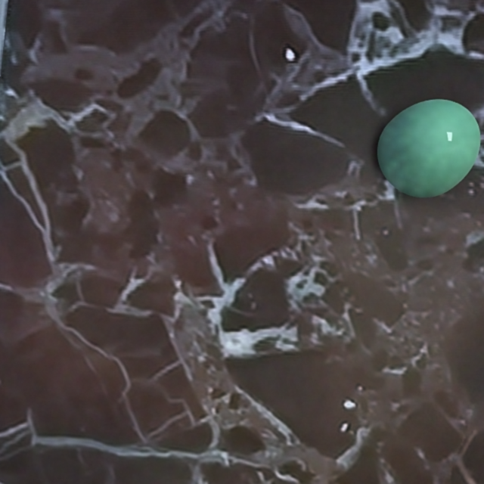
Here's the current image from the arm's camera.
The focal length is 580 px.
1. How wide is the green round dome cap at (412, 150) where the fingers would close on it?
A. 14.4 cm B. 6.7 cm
B
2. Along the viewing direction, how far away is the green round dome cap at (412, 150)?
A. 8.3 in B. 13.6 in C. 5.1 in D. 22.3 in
B
